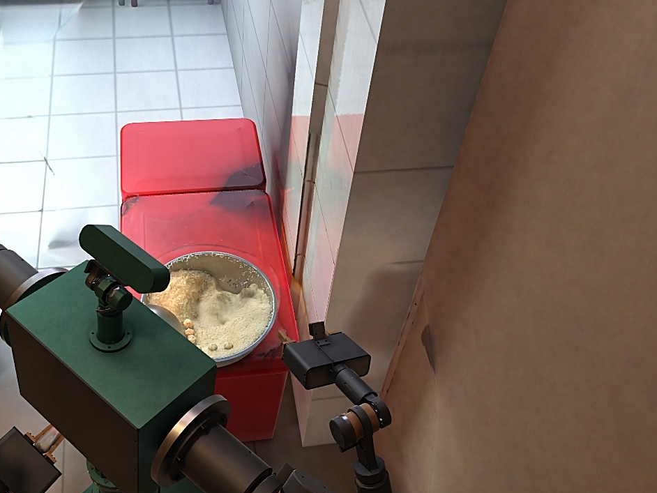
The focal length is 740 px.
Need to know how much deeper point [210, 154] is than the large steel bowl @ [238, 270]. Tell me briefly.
Taking the large steel bowl @ [238, 270] as the reference, point [210, 154] is farther away by 0.42 meters.
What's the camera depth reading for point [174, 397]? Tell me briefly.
Point [174, 397] has a depth from the camera of 1.13 meters.
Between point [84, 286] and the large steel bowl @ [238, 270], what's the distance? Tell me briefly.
Going straight from point [84, 286] to the large steel bowl @ [238, 270] covers 0.84 meters.
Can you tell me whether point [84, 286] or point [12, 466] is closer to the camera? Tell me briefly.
Between point [84, 286] and point [12, 466], the lens is nearest to point [84, 286].
